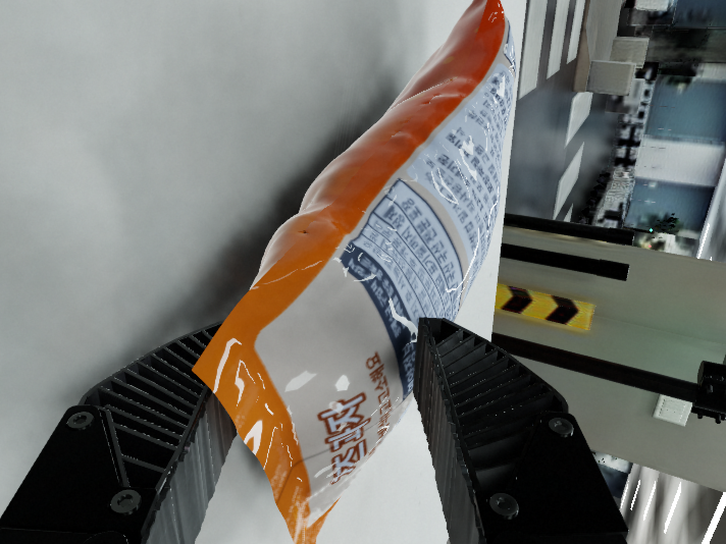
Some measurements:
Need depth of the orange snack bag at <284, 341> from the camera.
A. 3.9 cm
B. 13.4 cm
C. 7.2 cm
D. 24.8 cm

B. 13.4 cm

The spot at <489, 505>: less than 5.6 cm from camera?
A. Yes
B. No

B. No

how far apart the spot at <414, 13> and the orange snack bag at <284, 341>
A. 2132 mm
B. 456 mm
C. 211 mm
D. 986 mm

C. 211 mm

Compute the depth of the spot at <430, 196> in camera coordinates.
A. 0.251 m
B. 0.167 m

B. 0.167 m

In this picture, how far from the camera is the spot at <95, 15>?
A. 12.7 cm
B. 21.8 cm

A. 12.7 cm

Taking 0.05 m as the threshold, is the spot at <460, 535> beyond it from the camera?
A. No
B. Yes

B. Yes

